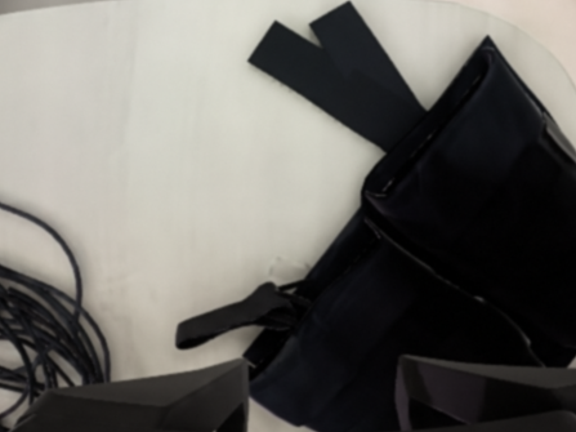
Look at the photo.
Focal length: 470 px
Question: For this image, determine the depth of the black bag at (x=505, y=197). Answer in a sentence.
Answer: The camera is 7.7 in from the black bag at (x=505, y=197).

Question: Work out how far the spot at (x=30, y=174) is from the black bag at (x=505, y=197). Tell me briefly.
Answer: Around 9.5 in, point to point.

Question: What distance separates the spot at (x=86, y=319) from the spot at (x=320, y=5)? Tell me briefly.
Answer: Estimated: 8.0 in.

Question: Is the gap between the camera and the spot at (x=36, y=261) smaller than 4 in?
Answer: No

